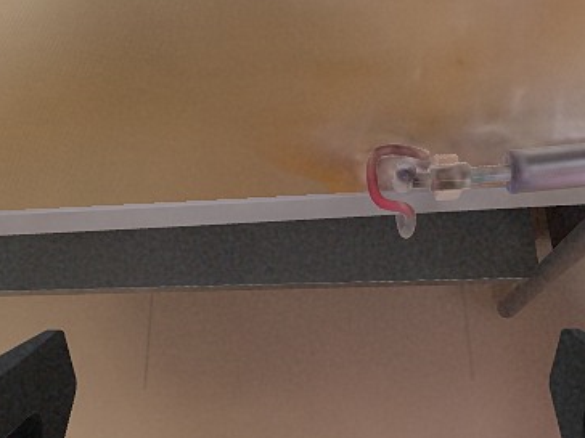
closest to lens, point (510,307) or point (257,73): Point (257,73).
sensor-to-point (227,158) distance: 44.0 cm.
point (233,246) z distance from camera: 104.5 cm.
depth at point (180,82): 46.5 cm.
